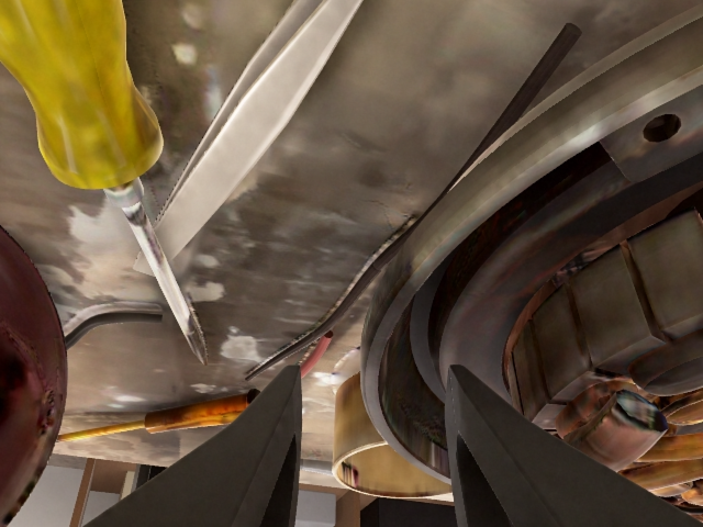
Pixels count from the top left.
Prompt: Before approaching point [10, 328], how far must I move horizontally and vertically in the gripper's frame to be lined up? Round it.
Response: 11 centimeters to the left, 2 centimeters down

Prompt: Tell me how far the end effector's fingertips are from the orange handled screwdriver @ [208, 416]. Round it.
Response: 13 centimeters

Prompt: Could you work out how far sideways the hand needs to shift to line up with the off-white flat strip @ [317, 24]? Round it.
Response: 1 centimeter to the left

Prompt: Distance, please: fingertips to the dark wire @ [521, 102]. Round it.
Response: 7 centimeters

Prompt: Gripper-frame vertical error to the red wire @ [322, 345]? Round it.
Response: 4 centimeters down

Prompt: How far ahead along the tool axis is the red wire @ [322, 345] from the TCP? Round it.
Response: 7 centimeters

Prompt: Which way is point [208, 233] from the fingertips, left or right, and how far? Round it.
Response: 4 centimeters to the left

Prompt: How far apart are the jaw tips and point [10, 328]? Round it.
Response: 12 centimeters

